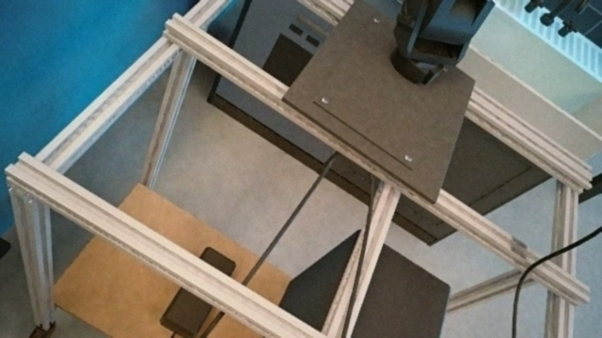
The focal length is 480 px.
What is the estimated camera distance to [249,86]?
49.4 centimetres

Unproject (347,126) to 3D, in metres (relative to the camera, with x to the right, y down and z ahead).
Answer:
(0.048, -0.044, 0.491)

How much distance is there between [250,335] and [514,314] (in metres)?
0.433

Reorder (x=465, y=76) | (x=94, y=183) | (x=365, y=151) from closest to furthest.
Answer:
(x=365, y=151) → (x=465, y=76) → (x=94, y=183)

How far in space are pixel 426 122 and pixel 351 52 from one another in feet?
0.387

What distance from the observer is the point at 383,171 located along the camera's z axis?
20.16 inches

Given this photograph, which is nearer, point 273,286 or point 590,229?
point 273,286

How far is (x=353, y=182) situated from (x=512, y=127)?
58.9 cm

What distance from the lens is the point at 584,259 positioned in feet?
4.879

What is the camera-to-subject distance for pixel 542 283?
532 millimetres

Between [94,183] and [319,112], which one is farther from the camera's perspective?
[94,183]

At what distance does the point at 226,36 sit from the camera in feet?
4.368

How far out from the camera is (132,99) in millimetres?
454

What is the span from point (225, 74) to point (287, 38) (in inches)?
19.40

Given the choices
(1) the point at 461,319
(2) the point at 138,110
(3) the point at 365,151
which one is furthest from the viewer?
(1) the point at 461,319

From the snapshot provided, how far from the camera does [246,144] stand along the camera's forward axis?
1184mm

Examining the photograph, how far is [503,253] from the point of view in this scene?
52.8cm

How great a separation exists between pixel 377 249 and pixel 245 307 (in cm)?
15.8

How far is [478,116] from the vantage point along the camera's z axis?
0.627 m

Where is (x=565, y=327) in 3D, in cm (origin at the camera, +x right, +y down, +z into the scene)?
(29.2, 17.5, 52.6)

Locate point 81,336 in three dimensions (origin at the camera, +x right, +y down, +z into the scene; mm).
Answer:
(-387, 296, 842)

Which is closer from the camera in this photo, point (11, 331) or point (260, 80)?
point (260, 80)

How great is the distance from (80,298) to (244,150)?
0.549m
